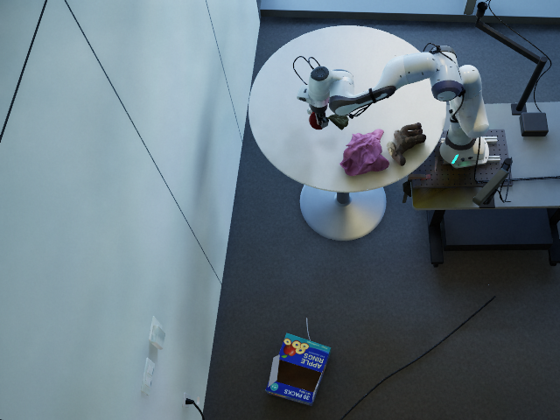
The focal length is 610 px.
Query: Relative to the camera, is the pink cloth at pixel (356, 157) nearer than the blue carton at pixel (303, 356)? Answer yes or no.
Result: Yes.
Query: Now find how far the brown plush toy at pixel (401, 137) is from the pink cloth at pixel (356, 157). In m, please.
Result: The segment joining the pink cloth at pixel (356, 157) and the brown plush toy at pixel (401, 137) has a length of 0.22m.
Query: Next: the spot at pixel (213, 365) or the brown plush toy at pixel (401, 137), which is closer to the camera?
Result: For the spot at pixel (213, 365) versus the brown plush toy at pixel (401, 137), closer to the camera is the brown plush toy at pixel (401, 137).
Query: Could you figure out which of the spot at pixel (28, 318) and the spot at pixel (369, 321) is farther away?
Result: From the camera's viewpoint, the farther of the spot at pixel (28, 318) and the spot at pixel (369, 321) is the spot at pixel (369, 321).
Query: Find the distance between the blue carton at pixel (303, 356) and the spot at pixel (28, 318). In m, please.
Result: Straight-line distance, the blue carton at pixel (303, 356) to the spot at pixel (28, 318): 2.12m.
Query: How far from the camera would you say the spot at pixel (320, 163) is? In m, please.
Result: From the lens, the spot at pixel (320, 163) is about 2.76m away.
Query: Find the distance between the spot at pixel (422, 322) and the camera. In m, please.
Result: From the viewpoint of this photo, the spot at pixel (422, 322) is 3.52m away.
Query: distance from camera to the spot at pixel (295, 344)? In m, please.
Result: From where the picture was taken, the spot at pixel (295, 344) is about 3.39m away.
